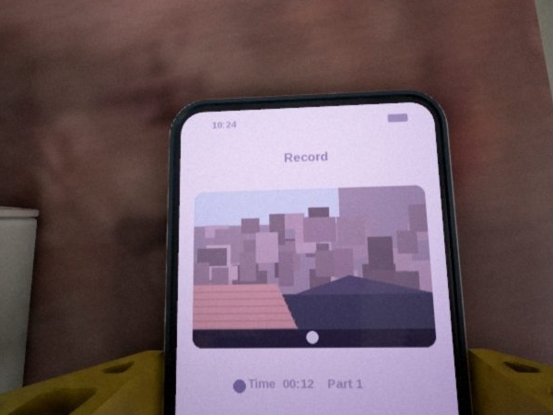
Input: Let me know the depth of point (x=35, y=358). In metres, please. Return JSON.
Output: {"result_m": 0.113}
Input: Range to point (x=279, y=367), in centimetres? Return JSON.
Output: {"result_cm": 8.3}
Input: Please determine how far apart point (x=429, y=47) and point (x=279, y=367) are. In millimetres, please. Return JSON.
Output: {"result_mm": 103}
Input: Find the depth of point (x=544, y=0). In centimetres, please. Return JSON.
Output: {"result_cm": 85.4}
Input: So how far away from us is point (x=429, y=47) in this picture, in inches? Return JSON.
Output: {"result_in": 4.2}
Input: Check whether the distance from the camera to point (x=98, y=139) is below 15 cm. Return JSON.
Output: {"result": true}
